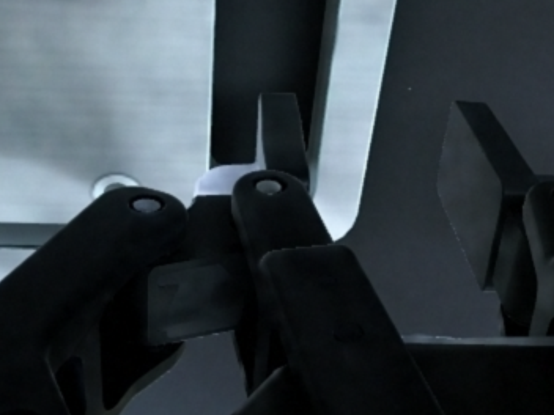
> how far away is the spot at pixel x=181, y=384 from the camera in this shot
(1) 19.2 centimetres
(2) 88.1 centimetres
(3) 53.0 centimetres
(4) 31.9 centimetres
(4)
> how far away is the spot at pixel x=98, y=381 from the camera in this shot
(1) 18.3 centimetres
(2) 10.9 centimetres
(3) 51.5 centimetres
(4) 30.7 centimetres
(2)
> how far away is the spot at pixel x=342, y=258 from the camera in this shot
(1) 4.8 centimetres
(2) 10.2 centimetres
(2)
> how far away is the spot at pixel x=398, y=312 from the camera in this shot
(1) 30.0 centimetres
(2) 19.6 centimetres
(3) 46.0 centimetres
(1)
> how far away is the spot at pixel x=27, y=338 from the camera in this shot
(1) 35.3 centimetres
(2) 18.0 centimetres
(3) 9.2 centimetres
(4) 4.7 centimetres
(3)
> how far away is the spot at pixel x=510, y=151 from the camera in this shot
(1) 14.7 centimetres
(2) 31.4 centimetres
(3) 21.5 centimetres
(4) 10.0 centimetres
(1)
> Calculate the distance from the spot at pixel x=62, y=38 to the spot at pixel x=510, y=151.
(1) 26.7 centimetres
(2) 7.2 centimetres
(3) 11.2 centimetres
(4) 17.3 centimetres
(3)
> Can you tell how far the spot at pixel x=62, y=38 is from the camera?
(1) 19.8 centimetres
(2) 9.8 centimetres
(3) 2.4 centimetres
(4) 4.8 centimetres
(1)
